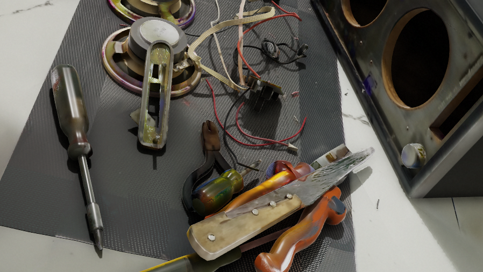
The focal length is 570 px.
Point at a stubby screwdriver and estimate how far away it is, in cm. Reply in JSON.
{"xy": [218, 189], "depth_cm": 41.6}
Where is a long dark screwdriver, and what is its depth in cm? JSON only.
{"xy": [75, 114], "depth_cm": 42.7}
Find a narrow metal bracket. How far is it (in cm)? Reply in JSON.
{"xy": [143, 120], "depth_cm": 45.4}
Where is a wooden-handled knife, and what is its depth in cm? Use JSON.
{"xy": [219, 237], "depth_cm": 38.0}
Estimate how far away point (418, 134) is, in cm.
51.1
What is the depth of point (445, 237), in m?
0.497
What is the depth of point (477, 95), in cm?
60.7
